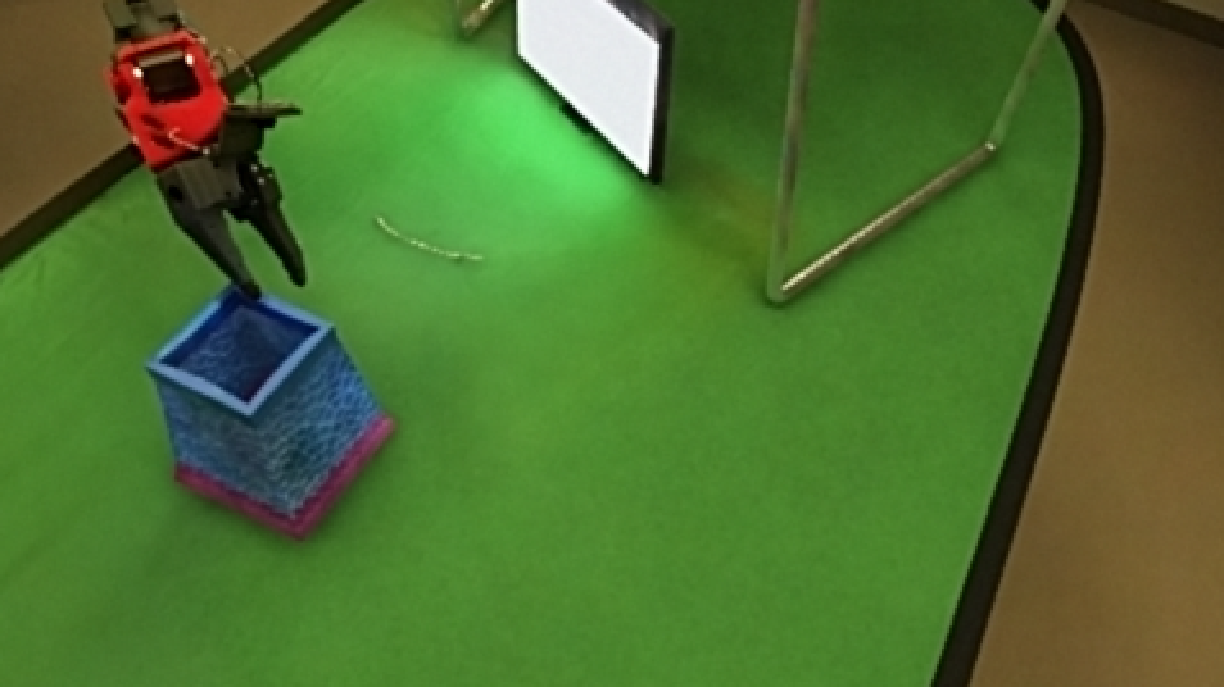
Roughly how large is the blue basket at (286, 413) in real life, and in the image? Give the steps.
Real size ≈ 18.2 cm
Edge pixels: (172, 337), (351, 480)
Size in pixels = √((351 − 172)² + (480 − 337)²) = 229 px
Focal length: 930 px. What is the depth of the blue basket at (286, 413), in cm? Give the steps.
Distance from the camera = focal length × real size / size in pixels = 930 × 18.2 / 229 = 73.9 cm
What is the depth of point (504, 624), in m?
0.727
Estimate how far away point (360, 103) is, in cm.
103.7
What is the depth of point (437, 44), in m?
1.117
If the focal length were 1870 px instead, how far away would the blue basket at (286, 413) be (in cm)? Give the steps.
Distance from the camera = focal length × real size / size in pixels = 1870 × 18.2 / 229 = 148.6 cm
